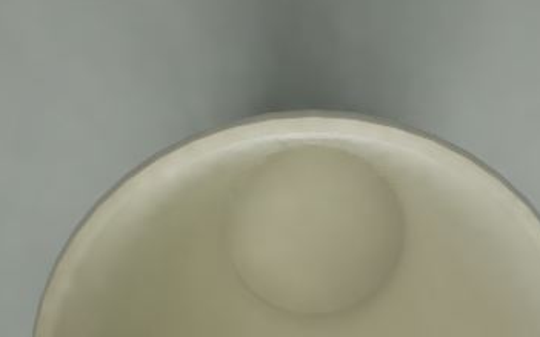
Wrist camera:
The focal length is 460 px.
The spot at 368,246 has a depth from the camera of 133mm.
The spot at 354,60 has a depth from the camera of 135mm.
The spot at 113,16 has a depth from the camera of 140mm.
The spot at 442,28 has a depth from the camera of 131mm.
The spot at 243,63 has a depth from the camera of 138mm.
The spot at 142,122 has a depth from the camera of 144mm.
